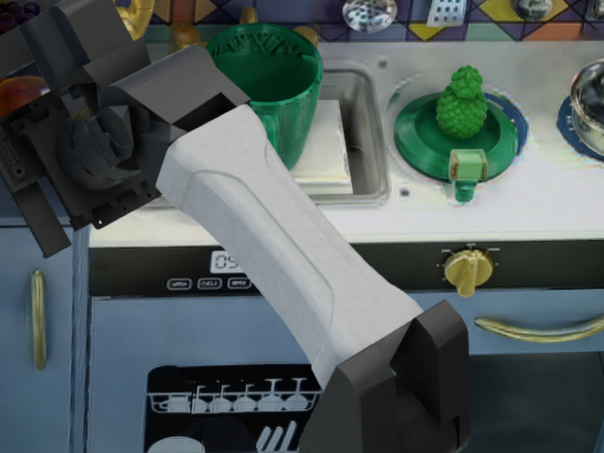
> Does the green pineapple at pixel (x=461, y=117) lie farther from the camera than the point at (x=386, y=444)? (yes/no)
yes
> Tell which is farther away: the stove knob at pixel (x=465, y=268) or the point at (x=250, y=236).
stove knob at pixel (x=465, y=268)
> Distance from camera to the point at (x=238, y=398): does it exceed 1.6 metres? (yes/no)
yes
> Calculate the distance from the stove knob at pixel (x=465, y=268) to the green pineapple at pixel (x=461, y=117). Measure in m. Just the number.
0.13
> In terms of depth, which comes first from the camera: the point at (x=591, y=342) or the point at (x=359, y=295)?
point at (x=359, y=295)
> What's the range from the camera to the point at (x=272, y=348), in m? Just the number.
2.00
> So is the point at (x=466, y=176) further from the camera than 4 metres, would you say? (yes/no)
no
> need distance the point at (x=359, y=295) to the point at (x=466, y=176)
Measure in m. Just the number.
0.51
